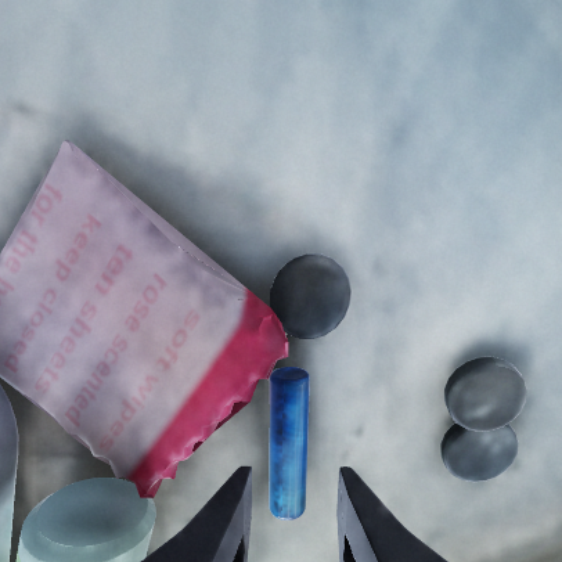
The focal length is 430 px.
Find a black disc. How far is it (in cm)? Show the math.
Location: (302, 288)
Edge pixels: (276, 316), (347, 274)
Size in pixels = sqrt((347 - 276)**2 + (316 - 274)**2) = 82 px
True size ~ 2.0 cm
Depth = focal length * true size / size in pixels = 430 * 2.0 / 82 = 10.5 cm
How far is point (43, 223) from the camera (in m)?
0.098
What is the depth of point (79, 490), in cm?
11.1
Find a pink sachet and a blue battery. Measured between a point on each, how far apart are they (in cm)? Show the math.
Pink sachet: pixel (112, 278), depth ~ 10.0 cm
Blue battery: pixel (285, 461), depth ~ 11.1 cm
Difference across the image ~ 6.2 cm
Depth difference = 11.1 - 10.0 = 1.1 cm
Straight-line distance = sqrt(difference across the image**2 + depth difference**2) = sqrt(6.2**2 + 1.1**2) = 6.3 cm
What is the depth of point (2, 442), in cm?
10.4
